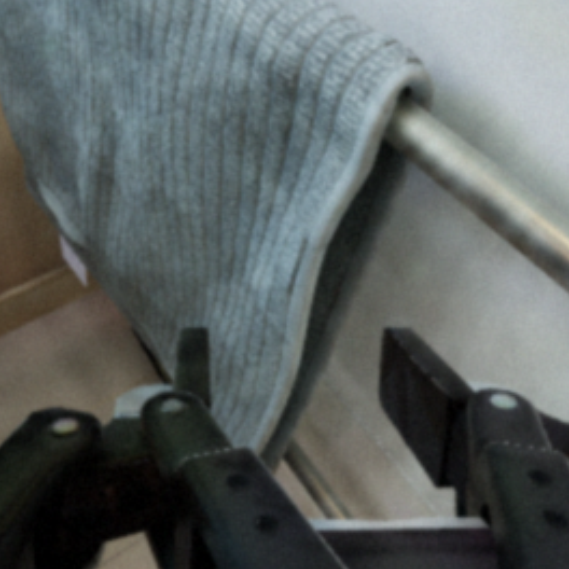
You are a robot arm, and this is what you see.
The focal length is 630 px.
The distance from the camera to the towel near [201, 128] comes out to 9.1 in.
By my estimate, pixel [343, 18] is 7.0 in from the camera.
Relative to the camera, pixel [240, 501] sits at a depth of 3.3 in.
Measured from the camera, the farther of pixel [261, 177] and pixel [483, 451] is pixel [261, 177].
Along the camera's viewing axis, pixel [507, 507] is 3.5 in out.
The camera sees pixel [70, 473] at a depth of 3.9 in.
